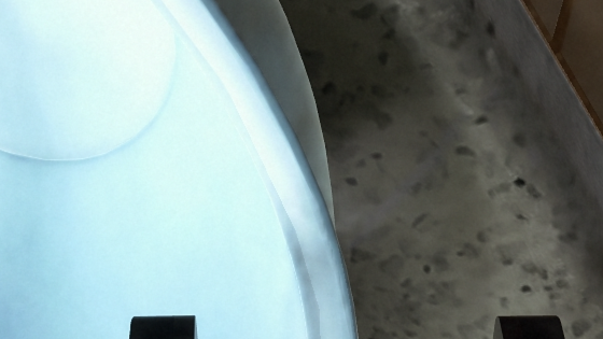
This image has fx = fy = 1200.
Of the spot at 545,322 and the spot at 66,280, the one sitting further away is the spot at 66,280.
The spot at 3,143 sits 25.2 centimetres from the camera.
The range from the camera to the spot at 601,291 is 23.3 centimetres.
